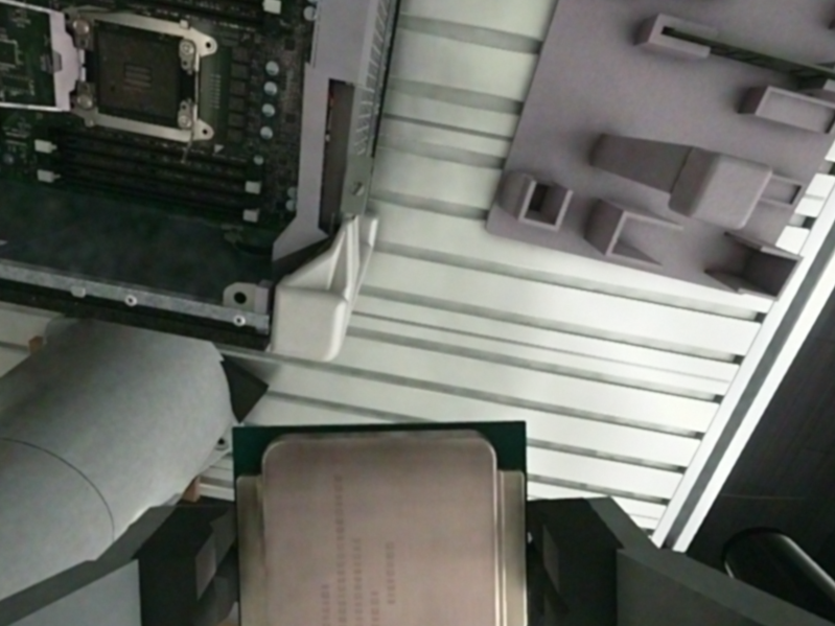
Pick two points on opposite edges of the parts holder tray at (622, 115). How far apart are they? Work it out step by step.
Actual size ≈ 21.5 cm
Edge pixels: (535, 67), (828, 151)
Size in the image = √((828 - 535)² + (151 - 67)²) = 305 px
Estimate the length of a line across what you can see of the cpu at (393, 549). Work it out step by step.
Actual size ≈ 5.1 cm
Edge pixels: (236, 553), (528, 547)
Size in the image = √((528 - 236)² + (553 - 547)²) = 292 px
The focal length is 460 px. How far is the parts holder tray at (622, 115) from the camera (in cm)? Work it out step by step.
Distance = focal length × actual size / size in the image = 460 × 21.5 / 305 = 32.4 cm
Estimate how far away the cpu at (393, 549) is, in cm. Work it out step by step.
Distance = focal length × actual size / size in the image = 460 × 5.1 / 292 = 8.0 cm
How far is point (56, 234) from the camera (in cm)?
26.6
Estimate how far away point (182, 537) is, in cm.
7.0
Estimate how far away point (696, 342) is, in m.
0.381
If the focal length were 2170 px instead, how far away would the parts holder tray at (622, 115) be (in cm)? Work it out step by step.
Distance = focal length × actual size / size in the image = 2170 × 21.5 / 305 = 153.0 cm
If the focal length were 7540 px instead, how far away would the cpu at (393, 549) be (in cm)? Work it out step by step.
Distance = focal length × actual size / size in the image = 7540 × 5.1 / 292 = 131.7 cm
